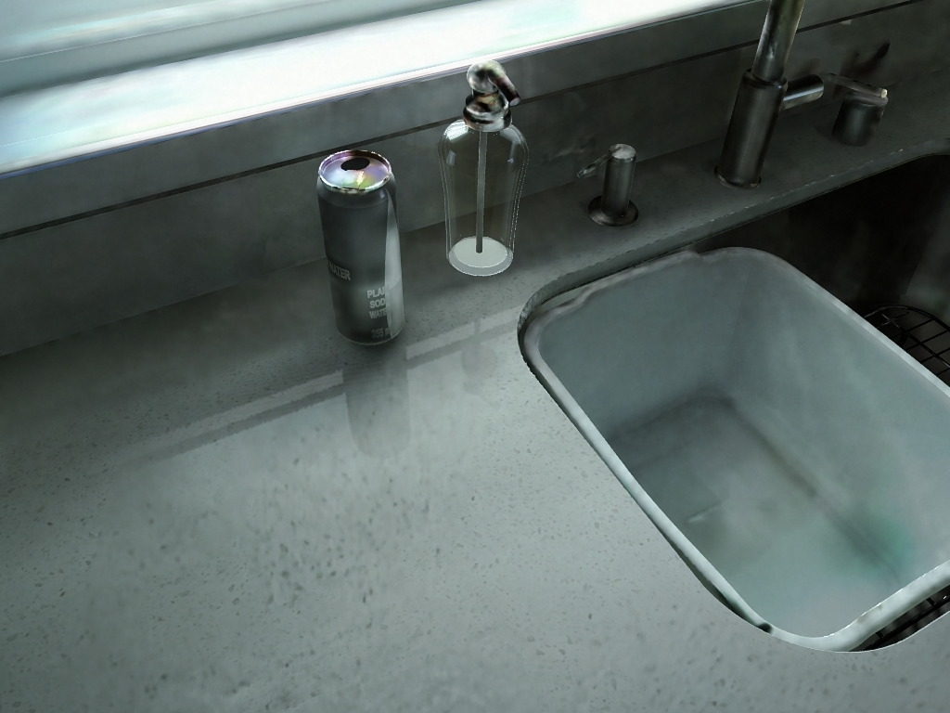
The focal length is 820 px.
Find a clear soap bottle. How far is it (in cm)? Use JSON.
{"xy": [474, 196], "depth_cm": 68.6}
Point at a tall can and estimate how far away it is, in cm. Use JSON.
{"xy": [365, 220], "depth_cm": 59.2}
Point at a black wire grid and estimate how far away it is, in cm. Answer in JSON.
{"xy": [921, 343], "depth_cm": 102.5}
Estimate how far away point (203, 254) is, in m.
0.702
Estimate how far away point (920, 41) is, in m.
1.004
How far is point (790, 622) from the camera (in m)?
0.754
